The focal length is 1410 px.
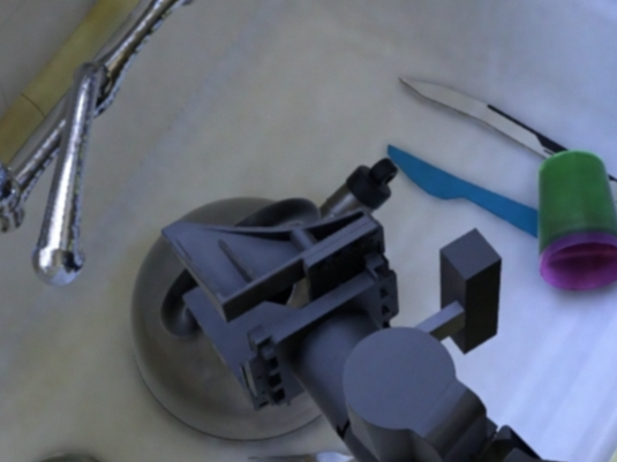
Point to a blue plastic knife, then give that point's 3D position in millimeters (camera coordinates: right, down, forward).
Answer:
[416,171], at (95, -53, 1238)

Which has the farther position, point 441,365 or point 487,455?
point 487,455

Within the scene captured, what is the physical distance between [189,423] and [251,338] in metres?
0.368

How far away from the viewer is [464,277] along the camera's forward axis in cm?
78.3

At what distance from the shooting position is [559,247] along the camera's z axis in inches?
44.81

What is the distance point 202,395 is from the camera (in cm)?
107.3

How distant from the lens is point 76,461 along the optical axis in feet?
3.703

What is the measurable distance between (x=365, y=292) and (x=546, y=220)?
1.341 ft

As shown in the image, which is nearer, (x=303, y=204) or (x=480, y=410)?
(x=480, y=410)

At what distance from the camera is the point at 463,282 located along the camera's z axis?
78.8 cm

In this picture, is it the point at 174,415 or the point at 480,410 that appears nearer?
the point at 480,410

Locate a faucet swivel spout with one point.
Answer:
[60, 266]

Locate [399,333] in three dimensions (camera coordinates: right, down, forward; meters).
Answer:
(0.046, 0.052, 0.713)

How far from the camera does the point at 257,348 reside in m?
0.785

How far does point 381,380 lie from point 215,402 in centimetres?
39.3

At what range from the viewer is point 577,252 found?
3.962 ft

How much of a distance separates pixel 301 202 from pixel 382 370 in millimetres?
318

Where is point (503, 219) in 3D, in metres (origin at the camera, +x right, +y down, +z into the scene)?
(0.170, -0.010, 1.226)

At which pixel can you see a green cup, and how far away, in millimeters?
(569, 260), 1203 millimeters

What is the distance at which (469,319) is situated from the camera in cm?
82.4
